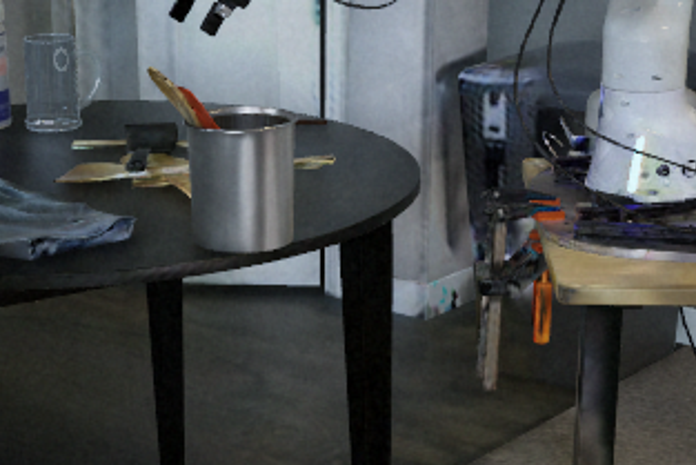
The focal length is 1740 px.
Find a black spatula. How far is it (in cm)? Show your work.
Position in the image: (167, 141)
Edges: (124, 147), (175, 147)
Size in the image = 175 - 124 = 51 px
Actual size ≈ 8.1 cm
Depth = focal length × actual size / size in the image = 1740 × 8.1 / 51 = 276.4 cm
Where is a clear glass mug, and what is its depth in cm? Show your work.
Position in the image: (58, 83)
Edges: (63, 33), (63, 131)
Size in the image = 131 - 33 = 98 px
Actual size ≈ 16.8 cm
Depth = focal length × actual size / size in the image = 1740 × 16.8 / 98 = 298.3 cm
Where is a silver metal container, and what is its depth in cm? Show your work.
Position in the image: (221, 163)
Edges: (189, 180), (292, 180)
Size in the image = 292 - 189 = 103 px
Actual size ≈ 13.0 cm
Depth = focal length × actual size / size in the image = 1740 × 13.0 / 103 = 219.6 cm
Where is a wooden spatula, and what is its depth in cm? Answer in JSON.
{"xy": [96, 174], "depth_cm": 255.5}
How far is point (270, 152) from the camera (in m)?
2.14
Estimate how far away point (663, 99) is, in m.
2.30
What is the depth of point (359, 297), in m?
2.52
